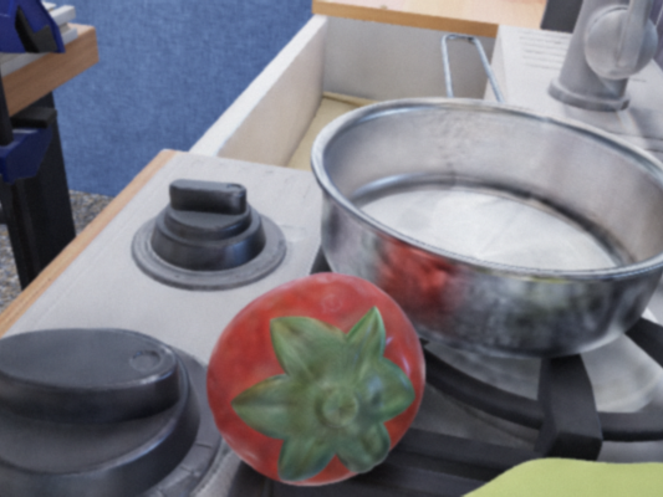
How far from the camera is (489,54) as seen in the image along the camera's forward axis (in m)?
0.563

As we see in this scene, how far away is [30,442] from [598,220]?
0.163m

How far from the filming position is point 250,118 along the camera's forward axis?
14.94 inches

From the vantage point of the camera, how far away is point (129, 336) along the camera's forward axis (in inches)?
5.66

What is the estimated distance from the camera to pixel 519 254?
187 mm

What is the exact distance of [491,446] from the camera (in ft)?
0.458

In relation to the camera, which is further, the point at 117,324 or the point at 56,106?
the point at 56,106

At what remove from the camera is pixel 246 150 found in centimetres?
38.3

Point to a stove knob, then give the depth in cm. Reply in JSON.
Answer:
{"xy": [93, 382], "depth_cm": 13.1}

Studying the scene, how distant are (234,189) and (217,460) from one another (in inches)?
3.44

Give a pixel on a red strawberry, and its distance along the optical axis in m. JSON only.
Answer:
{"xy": [301, 354], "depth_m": 0.112}

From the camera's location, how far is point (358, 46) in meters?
0.580

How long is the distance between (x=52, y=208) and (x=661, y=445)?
44.9 centimetres

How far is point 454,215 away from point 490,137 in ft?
0.098

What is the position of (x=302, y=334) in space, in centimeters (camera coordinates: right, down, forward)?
(-0.5, 1.5, 11.2)

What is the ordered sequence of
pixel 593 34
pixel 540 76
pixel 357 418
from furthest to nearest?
pixel 540 76
pixel 593 34
pixel 357 418

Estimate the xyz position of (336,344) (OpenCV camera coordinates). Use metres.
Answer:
(0.001, 0.017, 0.113)

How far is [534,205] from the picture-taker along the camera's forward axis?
0.211 metres

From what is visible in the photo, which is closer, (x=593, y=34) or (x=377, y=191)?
(x=377, y=191)
